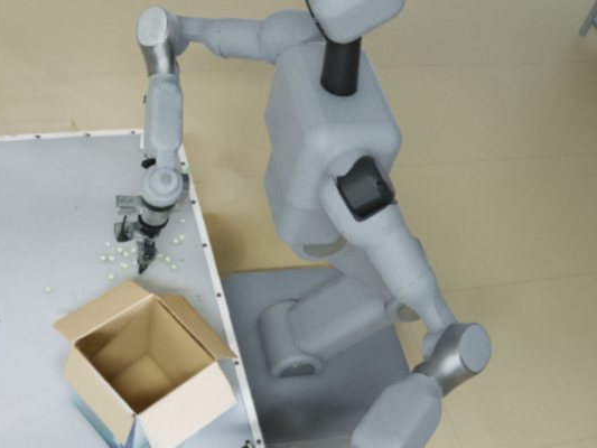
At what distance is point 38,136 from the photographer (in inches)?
87.92

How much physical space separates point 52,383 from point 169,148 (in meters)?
0.575

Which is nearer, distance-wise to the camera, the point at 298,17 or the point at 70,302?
the point at 298,17

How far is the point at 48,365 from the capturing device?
5.896ft

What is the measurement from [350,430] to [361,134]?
3.282 feet

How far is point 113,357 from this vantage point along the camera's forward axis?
5.732 ft

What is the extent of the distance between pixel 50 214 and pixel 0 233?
5.26 inches

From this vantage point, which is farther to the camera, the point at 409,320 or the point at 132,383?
the point at 409,320

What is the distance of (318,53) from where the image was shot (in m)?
1.610

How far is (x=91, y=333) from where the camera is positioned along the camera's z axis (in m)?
1.603

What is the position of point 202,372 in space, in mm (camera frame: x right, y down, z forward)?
(-189, 291, 1594)

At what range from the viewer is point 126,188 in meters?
2.178

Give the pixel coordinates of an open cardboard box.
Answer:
(151, 341)

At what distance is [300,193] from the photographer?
156.6 centimetres

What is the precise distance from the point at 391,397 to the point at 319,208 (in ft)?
1.310

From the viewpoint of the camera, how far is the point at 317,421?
7.109ft

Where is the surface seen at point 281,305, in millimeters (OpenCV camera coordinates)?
(-47, 228, 2277)

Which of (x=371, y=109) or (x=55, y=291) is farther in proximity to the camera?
(x=55, y=291)
